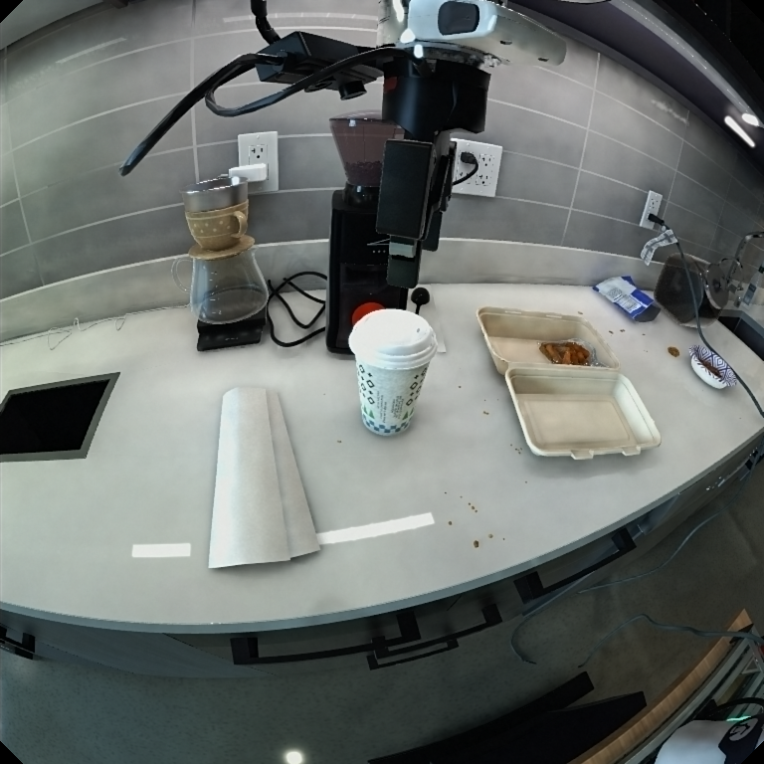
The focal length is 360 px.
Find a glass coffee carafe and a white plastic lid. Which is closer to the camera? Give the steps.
Glass coffee carafe: at (223, 291), depth ≈ 50.6 cm
White plastic lid: at (407, 330), depth ≈ 36.2 cm
Compare the depths: 36.2 < 50.6
Closer: white plastic lid
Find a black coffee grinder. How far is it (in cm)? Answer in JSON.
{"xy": [360, 226], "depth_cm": 43.1}
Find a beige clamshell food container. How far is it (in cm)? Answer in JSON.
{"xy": [601, 405], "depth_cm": 47.6}
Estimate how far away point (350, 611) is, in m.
0.273
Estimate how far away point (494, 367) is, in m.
0.547
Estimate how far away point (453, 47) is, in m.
0.149
